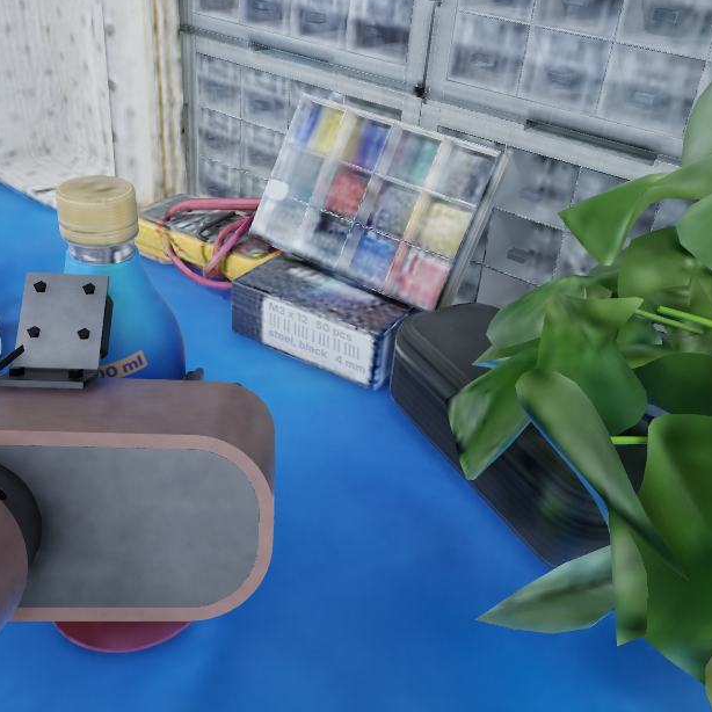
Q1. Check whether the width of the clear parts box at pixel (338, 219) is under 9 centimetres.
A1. Nope.

